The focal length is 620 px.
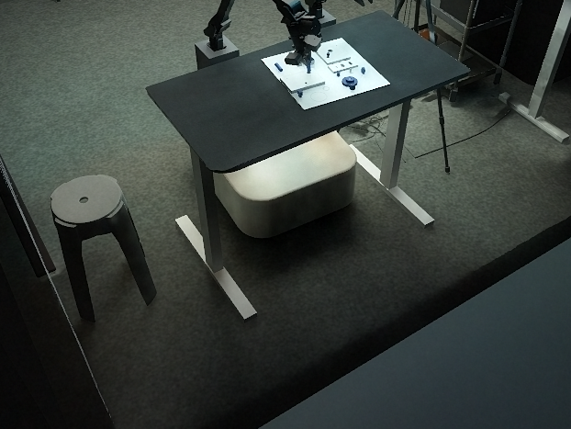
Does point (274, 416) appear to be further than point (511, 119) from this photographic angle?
No

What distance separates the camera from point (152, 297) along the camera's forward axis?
2.786 metres

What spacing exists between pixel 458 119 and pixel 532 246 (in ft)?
3.307

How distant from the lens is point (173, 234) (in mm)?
3061

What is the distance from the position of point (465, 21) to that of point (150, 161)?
1.950 meters

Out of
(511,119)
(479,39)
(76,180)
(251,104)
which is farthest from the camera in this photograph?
(479,39)

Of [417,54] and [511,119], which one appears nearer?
[417,54]

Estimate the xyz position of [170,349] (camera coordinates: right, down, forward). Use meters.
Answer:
(-0.478, 0.560, 2.620)

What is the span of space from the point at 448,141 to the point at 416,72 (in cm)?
112.8

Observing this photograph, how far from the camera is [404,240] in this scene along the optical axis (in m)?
3.033

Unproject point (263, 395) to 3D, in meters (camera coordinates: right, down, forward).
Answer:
(-0.088, 0.710, 2.476)

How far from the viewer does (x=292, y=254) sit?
2.970m

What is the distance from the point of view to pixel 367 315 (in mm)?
2732

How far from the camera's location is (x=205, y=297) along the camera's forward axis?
2.803 meters

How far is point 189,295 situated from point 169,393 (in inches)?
18.66

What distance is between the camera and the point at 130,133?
3.598 m

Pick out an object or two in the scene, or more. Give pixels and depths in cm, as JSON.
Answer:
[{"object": "cart", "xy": [478, 70], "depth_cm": 384.8}, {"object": "stool", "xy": [107, 201], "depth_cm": 243.2}, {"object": "white task board", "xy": [327, 80], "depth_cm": 245.4}]

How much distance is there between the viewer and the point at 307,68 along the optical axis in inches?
96.39
